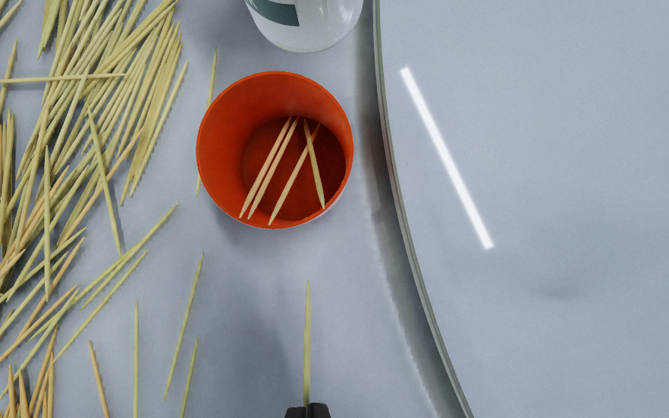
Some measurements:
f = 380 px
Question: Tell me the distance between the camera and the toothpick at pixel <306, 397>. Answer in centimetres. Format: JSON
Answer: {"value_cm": 10.0}

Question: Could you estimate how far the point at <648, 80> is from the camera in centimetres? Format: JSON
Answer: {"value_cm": 12.3}

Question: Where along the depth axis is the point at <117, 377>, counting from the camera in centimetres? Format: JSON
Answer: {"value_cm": 15.3}

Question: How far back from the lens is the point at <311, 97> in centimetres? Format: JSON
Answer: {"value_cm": 12.0}

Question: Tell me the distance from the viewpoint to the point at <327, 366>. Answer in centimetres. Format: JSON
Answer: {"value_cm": 15.1}

